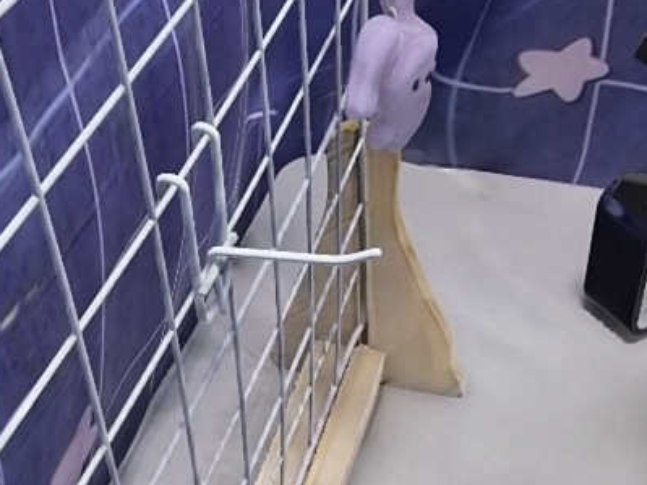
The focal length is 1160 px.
- the purple bunny plush keychain seen at x=372, y=94 z-depth (centimeters): 49
- pixel x=377, y=62 range from camera (centimeters): 48
- pixel x=120, y=227 depth (centimeters): 58
- farther object (pixel x=112, y=304 | pixel x=629, y=13): pixel x=629, y=13
- greater camera distance (pixel x=132, y=432, pixel x=317, y=201): pixel x=317, y=201
- viewer distance to pixel x=506, y=435 (centimeters): 73
- the purple bunny plush keychain seen at x=372, y=94 to pixel x=506, y=435 dist (centimeters): 32
